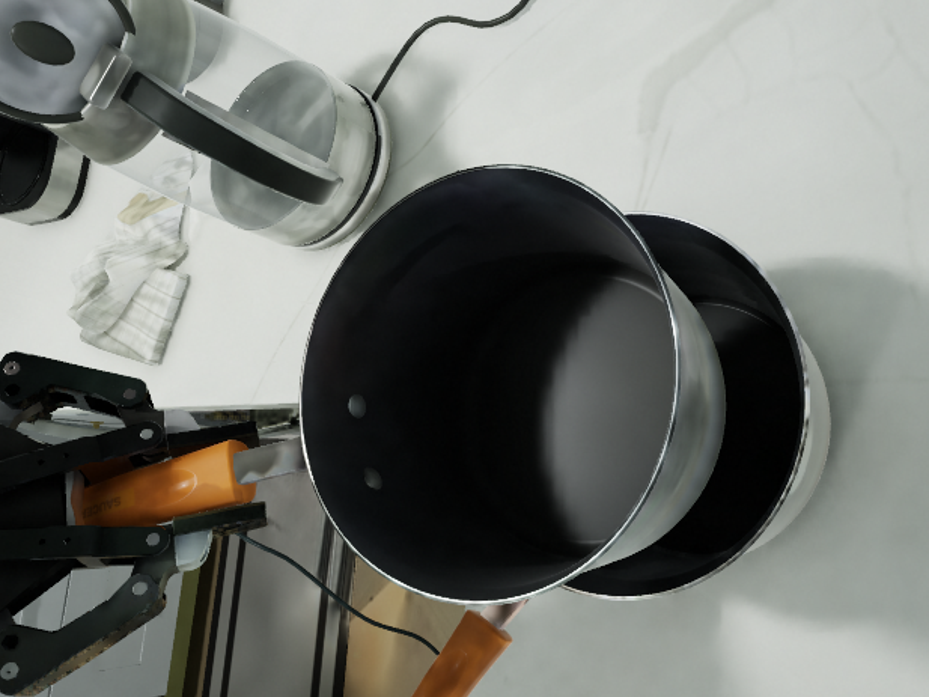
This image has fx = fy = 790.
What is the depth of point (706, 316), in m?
0.512
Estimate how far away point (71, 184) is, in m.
0.946
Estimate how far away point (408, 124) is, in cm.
69.9
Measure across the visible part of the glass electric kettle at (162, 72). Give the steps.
Real size ≈ 13.5 cm
Edges: (113, 171), (197, 3)
Size in pixels = √((197 − 113)² + (171 − 3)²) = 188 px
